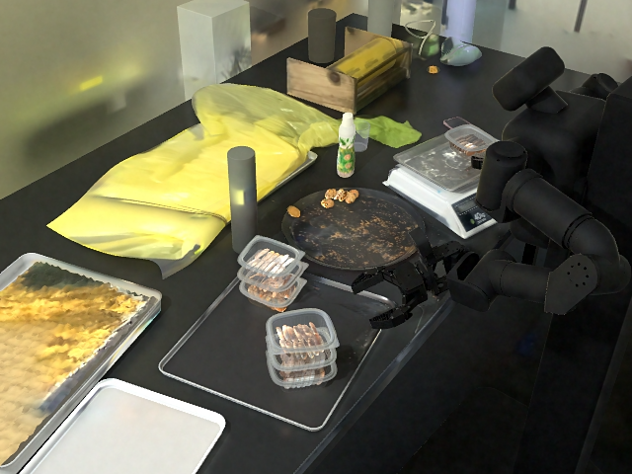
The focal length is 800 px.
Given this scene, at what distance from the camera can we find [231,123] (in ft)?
8.927

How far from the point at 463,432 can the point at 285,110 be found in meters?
1.269

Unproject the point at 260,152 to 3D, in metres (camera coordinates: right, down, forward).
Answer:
(-0.177, -0.267, 2.535)

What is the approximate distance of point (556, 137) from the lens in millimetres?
1680

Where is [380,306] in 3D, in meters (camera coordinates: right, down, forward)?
(0.163, 0.176, 2.022)

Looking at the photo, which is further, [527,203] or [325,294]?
[325,294]

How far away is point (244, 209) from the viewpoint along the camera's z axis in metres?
2.107

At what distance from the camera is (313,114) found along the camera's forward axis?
9.367 feet

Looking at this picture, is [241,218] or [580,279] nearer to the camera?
[580,279]

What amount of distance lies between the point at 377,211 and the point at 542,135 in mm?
747

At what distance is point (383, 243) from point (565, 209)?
775mm

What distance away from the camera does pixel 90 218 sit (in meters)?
2.274

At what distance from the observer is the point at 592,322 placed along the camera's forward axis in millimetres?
1883

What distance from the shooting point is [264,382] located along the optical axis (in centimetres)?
180.6

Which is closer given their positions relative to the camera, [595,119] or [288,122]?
[595,119]

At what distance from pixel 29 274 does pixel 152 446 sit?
2.199 ft

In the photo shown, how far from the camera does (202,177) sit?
2428 millimetres

